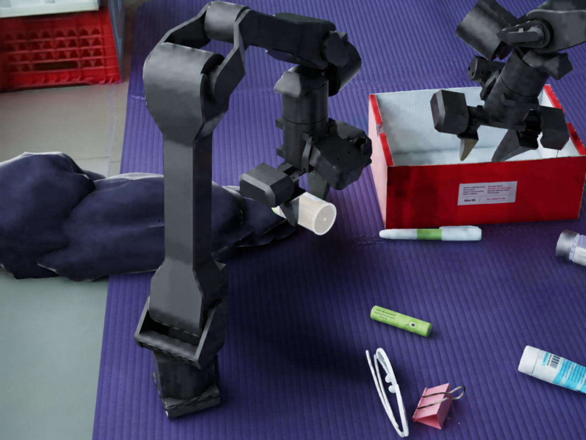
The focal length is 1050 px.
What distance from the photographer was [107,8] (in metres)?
1.769

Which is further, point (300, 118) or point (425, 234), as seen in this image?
point (425, 234)

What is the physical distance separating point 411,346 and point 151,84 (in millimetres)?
466

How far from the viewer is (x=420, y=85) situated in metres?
1.791

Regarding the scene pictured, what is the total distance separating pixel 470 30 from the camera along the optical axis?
134.3 centimetres

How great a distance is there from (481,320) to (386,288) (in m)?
0.131

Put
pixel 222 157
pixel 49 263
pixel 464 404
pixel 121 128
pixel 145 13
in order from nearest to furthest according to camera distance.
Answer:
pixel 464 404, pixel 49 263, pixel 222 157, pixel 121 128, pixel 145 13

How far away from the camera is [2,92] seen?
183.8 cm

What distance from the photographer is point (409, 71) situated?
1.839 meters

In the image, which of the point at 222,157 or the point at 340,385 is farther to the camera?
the point at 222,157

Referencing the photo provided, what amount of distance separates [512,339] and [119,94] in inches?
34.50

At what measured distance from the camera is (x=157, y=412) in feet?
3.871

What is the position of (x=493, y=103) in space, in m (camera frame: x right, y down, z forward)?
(0.263, -0.153, 1.374)

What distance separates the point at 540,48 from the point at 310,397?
507 millimetres

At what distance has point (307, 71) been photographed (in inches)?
49.13

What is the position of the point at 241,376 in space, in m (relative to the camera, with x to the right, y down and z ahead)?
(-0.061, 0.183, 1.224)

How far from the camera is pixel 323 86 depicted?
1.250 meters
